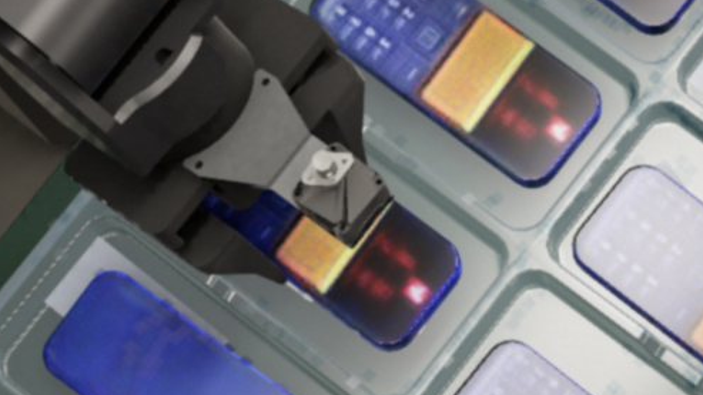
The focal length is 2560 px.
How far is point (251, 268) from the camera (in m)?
1.003
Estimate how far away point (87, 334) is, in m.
1.062
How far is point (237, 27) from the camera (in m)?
0.982
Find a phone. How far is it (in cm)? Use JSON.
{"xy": [407, 43], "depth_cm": 108.3}
